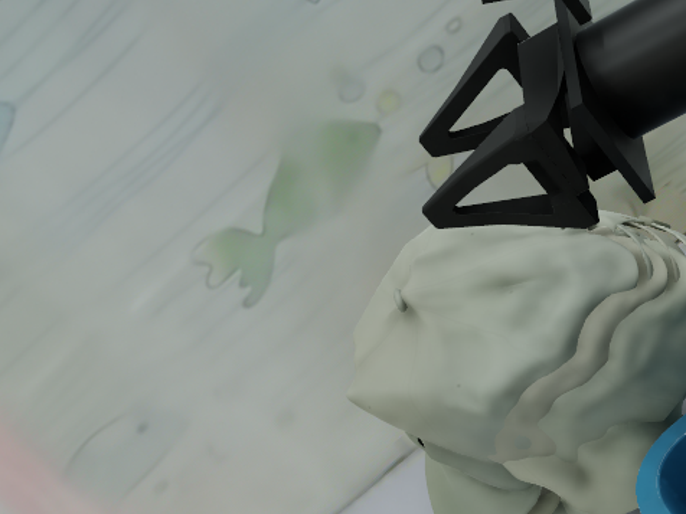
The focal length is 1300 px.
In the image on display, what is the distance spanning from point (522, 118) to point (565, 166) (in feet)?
0.097

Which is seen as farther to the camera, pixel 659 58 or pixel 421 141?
pixel 421 141

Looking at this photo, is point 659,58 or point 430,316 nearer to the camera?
point 659,58

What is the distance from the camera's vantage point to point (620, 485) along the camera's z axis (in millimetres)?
785

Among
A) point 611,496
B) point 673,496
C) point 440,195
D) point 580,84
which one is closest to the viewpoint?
point 580,84

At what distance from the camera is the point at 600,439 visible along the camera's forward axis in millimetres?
780

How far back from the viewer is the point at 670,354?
0.760m

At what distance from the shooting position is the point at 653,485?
728mm

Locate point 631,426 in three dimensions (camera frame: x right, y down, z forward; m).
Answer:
(0.171, 0.101, 0.775)

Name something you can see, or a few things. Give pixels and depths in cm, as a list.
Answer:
- pale cap [499, 326]: 75.8 cm

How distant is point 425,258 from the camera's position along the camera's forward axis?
0.785 metres

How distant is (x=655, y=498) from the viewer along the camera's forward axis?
722 mm

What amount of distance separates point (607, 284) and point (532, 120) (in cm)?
20.5

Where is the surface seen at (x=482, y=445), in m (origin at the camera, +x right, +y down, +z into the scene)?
(0.084, 0.114, 0.787)

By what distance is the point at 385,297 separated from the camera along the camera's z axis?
823 mm

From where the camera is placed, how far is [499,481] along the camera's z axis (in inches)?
33.02

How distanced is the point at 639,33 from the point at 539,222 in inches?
3.88

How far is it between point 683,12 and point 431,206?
14.5 centimetres
